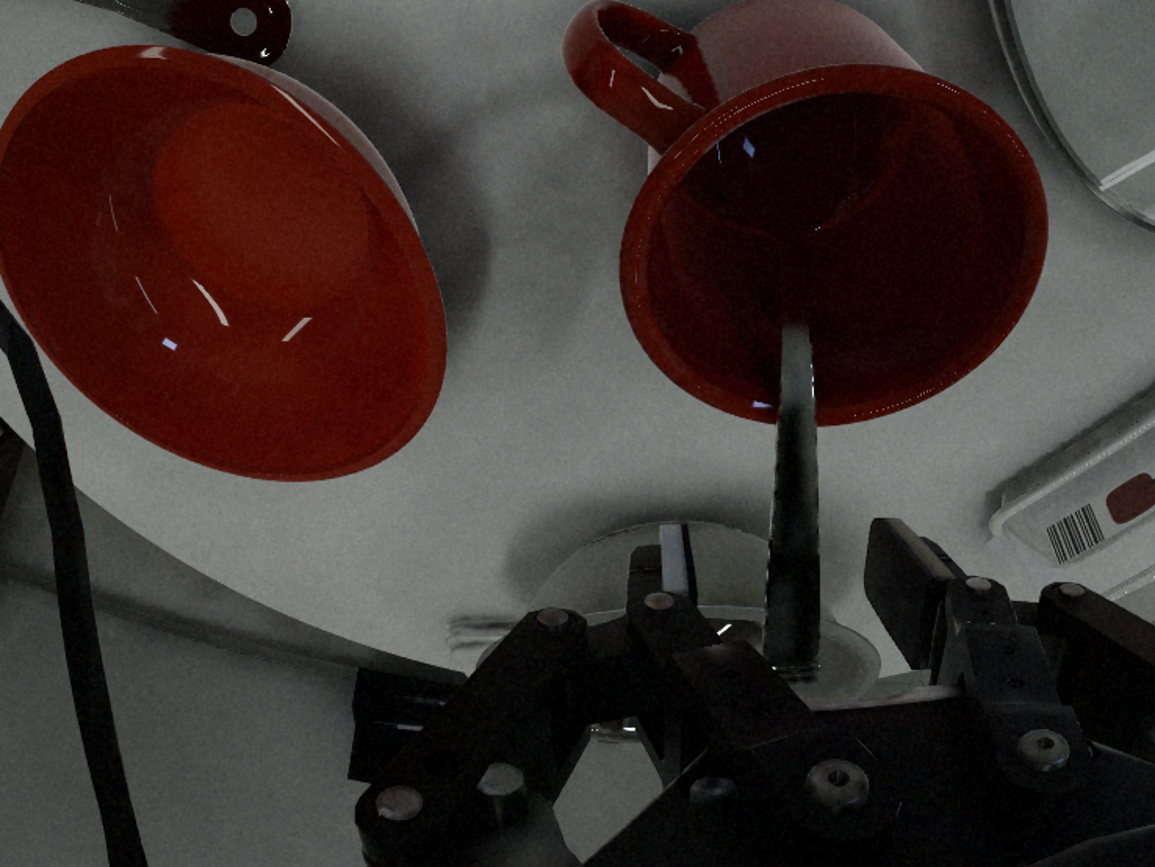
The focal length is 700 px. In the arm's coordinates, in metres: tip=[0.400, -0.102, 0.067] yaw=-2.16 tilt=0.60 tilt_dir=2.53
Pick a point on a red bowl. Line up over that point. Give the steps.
Red bowl: pixel (177, 277)
Going straight down, the gripper lands at: (740, 289)
Gap right in the image ≈ -0.212 m
Gap up in the image ≈ 0.018 m
Image right, in the arm's axes = (cos(yaw), sin(yaw)) = (cos(-2.16), sin(-2.16)) = (-0.556, -0.831)
Image up, in the arm's axes = (-sin(yaw), cos(yaw)) = (0.831, -0.556)
Move = gap right × image right + gap up × image up = -0.212 × (-0.556, -0.831) + 0.018 × (0.831, -0.556) = (0.133, 0.166) m
Target = tip + move = (0.400, -0.102) + (0.133, 0.166) = (0.533, 0.064) m
Length of the move = √(0.133² + 0.166²) = 0.213 m
Already lined up (within 0.02 m)? 0.213 ≥ 0.02, so no
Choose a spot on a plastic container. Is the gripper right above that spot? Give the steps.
Plastic container: pixel (1063, 462)
Going straight down, the gripper lands at: (740, 289)
Gap right in the image ≈ 0.173 m
Gap up in the image ≈ -0.091 m
Image right, in the arm's axes = (cos(yaw), sin(yaw)) = (cos(-2.16), sin(-2.16)) = (-0.556, -0.831)
Image up, in the arm's axes = (-sin(yaw), cos(yaw)) = (0.831, -0.556)
Move = gap right × image right + gap up × image up = 0.173 × (-0.556, -0.831) + (-0.091) × (0.831, -0.556) = (-0.172, -0.093) m
Target = tip + move = (0.400, -0.102) + (-0.172, -0.093) = (0.228, -0.195) m
Length of the move = √((-0.172)² + (-0.093)²) = 0.196 m
Lined up (within 0.02 m)? 0.196 ≥ 0.02, so no
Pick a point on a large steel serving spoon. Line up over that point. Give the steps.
Large steel serving spoon: pixel (183, 10)
Going straight down, the gripper lands at: (740, 289)
Gap right in the image ≈ -0.172 m
Gap up in the image ≈ 0.116 m
Image right, in the arm's axes = (cos(yaw), sin(yaw)) = (cos(-2.16), sin(-2.16)) = (-0.556, -0.831)
Image up, in the arm's axes = (-sin(yaw), cos(yaw)) = (0.831, -0.556)
Move = gap right × image right + gap up × image up = -0.172 × (-0.556, -0.831) + 0.116 × (0.831, -0.556) = (0.192, 0.078) m
Target = tip + move = (0.400, -0.102) + (0.192, 0.078) = (0.592, -0.024) m
Length of the move = √(0.192² + 0.078²) = 0.207 m
Already lined up (within 0.02 m)? 0.207 ≥ 0.02, so no
